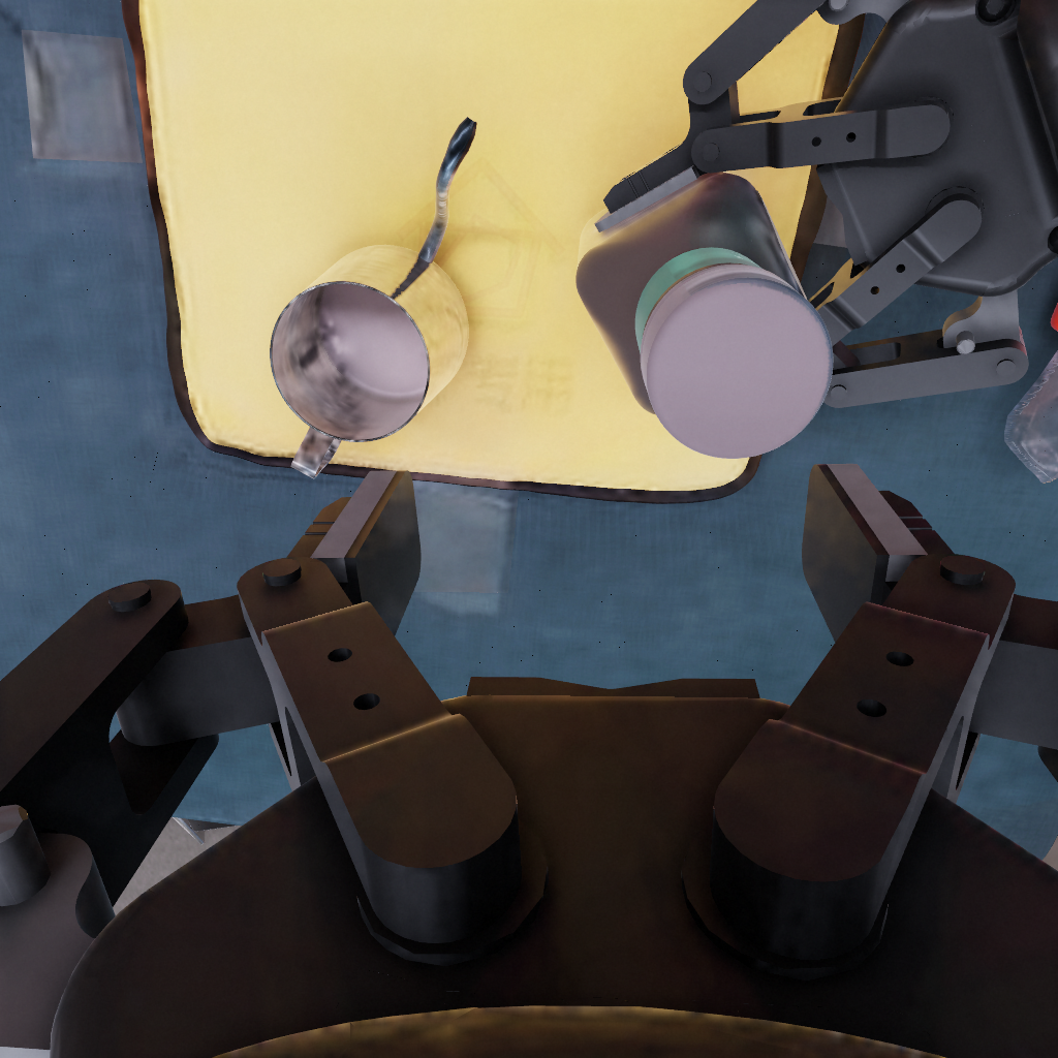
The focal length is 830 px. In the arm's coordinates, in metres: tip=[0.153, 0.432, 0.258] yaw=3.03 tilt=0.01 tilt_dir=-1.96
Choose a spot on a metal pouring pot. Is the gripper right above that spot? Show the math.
Metal pouring pot: at (373, 385)
Going straight down, the gripper lands at: (601, 293)
Offset right in the image ≈ -0.110 m
Offset up in the image ≈ -0.040 m
Image right, in the arm's axes = (cos(yaw), sin(yaw)) = (cos(3.03), sin(3.03)) = (-0.994, 0.111)
Image up, in the arm's axes = (-sin(yaw), cos(yaw)) = (-0.111, -0.994)
Move = offset right · image right + offset up · image up = -0.110 · (-0.994, 0.111) + (-0.040) · (-0.111, -0.994) = (0.114, 0.028) m
Goal = tip + move = (0.153, 0.432) + (0.114, 0.028) = (0.267, 0.460) m
Length of the move = √(0.114² + 0.028²) = 0.117 m
Lined up (within 0.02 m)? 0.117 ≥ 0.02, so no
